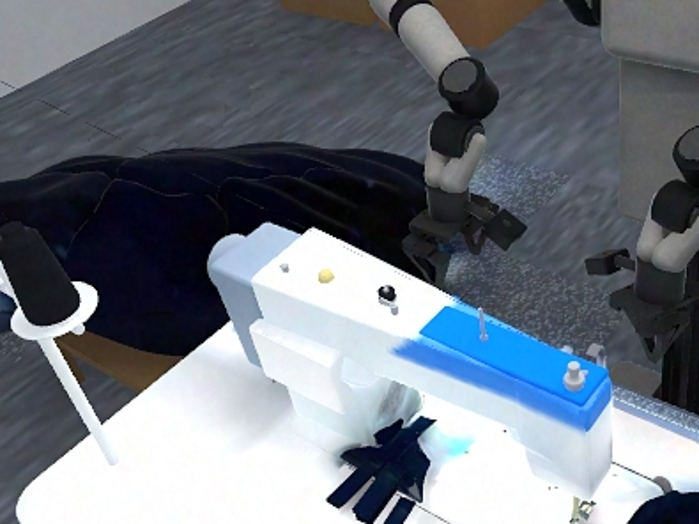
Operator: distance the spot at x=657, y=105 and the spot at x=657, y=100
(Unit: inches)
Robot: roughly 0.3 inches
Operator: Where along the depth axis is the spot at x=657, y=100, counting from the camera, in inches?
Robot: roughly 46.3 inches
Operator: Estimate depth: the spot at x=140, y=277. (Unit: inches)
Robot: roughly 74.8 inches
Operator: camera to the spot at x=480, y=351 distance pls
(Unit: inches)
Robot: roughly 36.0 inches
